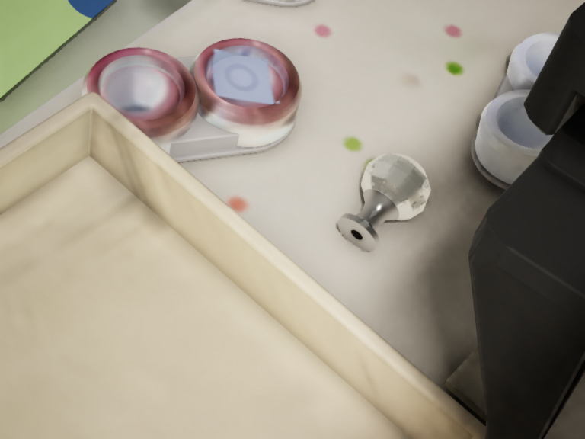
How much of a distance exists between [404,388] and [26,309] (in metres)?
0.089

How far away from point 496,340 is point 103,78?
174mm

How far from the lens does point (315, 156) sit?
13.03 inches

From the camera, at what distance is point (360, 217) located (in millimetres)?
307

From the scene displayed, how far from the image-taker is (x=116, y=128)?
0.295 meters

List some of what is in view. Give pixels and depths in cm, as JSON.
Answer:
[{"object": "crystal knob", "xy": [387, 193], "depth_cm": 30.9}]

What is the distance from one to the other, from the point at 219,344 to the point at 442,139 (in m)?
0.096

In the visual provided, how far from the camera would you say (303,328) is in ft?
0.939

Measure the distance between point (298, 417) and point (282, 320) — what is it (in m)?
0.025

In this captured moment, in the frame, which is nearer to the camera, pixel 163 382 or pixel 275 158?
pixel 163 382

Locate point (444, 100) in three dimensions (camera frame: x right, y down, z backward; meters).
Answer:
(0.044, -0.034, -0.351)

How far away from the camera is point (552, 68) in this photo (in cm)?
14.8

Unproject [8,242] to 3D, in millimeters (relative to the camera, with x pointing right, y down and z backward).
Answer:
(-68, 6, -293)

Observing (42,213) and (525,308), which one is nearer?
(525,308)

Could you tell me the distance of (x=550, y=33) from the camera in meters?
0.355

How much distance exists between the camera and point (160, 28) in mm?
350

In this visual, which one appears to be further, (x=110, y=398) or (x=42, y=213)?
(x=42, y=213)

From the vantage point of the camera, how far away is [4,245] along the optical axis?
293mm
